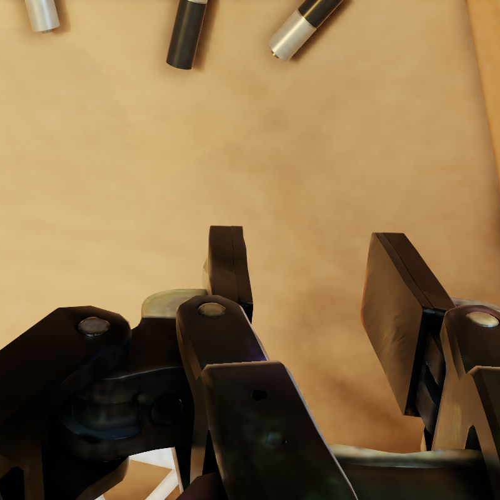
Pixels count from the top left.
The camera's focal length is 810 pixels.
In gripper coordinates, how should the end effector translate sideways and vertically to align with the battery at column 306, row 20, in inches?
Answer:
0.8 inches right, 1.3 inches up.
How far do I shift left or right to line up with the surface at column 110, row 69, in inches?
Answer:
2.2 inches left.
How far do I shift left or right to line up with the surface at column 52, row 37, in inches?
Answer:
3.1 inches left.
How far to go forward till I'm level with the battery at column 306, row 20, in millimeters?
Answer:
150 millimeters.
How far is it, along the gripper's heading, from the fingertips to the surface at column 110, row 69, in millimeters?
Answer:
170 millimeters.
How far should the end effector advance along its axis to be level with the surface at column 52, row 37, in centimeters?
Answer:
17.3 centimeters.
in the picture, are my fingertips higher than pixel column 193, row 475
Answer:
Yes.
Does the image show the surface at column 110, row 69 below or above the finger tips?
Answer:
Above.
